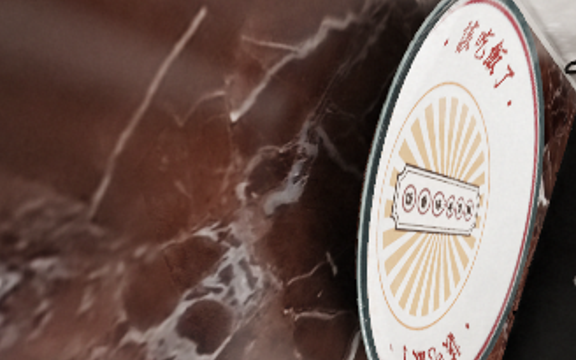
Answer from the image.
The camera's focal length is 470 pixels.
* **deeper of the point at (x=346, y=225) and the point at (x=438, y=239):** The point at (x=438, y=239)
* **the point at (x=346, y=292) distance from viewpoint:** 7 inches
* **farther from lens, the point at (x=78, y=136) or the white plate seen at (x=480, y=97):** The white plate seen at (x=480, y=97)
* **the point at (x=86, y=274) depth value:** 5 inches
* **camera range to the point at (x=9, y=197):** 4 inches
